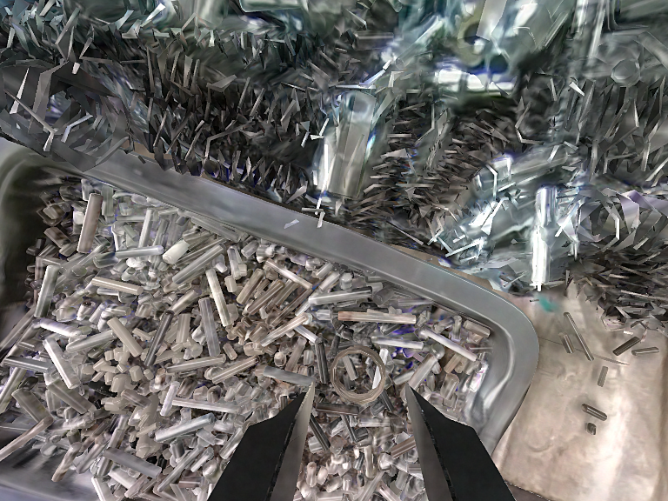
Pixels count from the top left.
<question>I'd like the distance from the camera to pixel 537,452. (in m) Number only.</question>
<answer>0.145</answer>
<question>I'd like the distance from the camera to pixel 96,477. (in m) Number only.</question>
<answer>0.145</answer>
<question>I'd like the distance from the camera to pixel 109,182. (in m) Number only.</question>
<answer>0.130</answer>
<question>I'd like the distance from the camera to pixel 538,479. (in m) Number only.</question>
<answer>0.145</answer>
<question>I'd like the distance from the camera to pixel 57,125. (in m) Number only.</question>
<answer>0.123</answer>
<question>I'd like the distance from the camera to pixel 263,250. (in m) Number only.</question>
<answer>0.135</answer>
